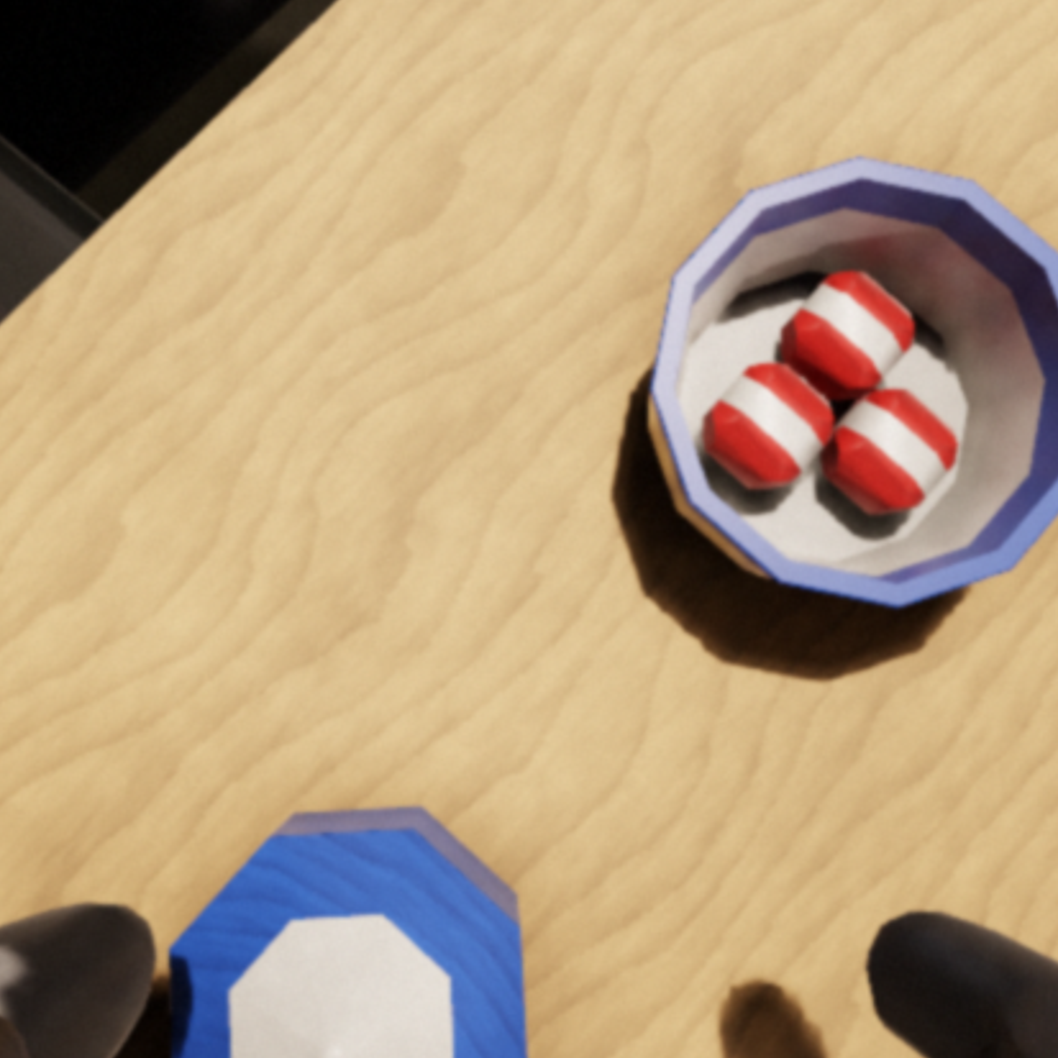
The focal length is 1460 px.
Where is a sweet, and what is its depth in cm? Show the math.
Position in the image: (869, 467)
Opposite edges: (850, 497), (927, 407)
Apparent size = sqrt((927 - 850)^2 + (497 - 407)^2) = 118 px
Physical size: about 1.4 cm
Depth = focal length * physical size / apparent size = 1460 * 1.4 / 118 = 17.3 cm
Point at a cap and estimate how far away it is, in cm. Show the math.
Position in the image: (349, 992)
Opposite edges: (171, 1014), (524, 996)
Apparent size = sqrt((524 - 171)^2 + (1014 - 996)^2) = 353 px
Physical size: about 3.7 cm
Depth = focal length * physical size / apparent size = 1460 * 3.7 / 353 = 15.3 cm
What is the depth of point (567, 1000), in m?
0.177
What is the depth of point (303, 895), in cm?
15.3
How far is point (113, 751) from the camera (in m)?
0.180
